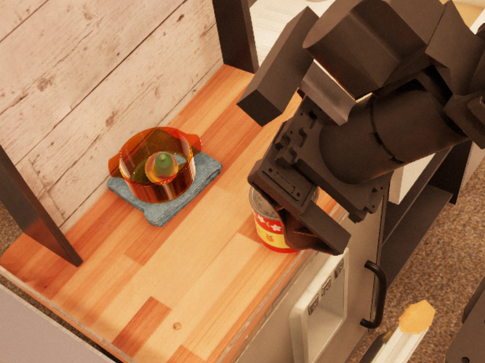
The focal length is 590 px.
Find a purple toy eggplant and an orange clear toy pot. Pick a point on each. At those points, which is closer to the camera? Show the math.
Purple toy eggplant: at (159, 162), depth ≈ 59.5 cm
Orange clear toy pot: at (130, 158), depth ≈ 66.7 cm
Comparison: 59.5 < 66.7
Closer to the camera: purple toy eggplant
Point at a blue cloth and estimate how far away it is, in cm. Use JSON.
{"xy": [161, 216], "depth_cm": 63.8}
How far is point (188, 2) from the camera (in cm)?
65.8
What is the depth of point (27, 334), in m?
0.30
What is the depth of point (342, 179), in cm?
45.5
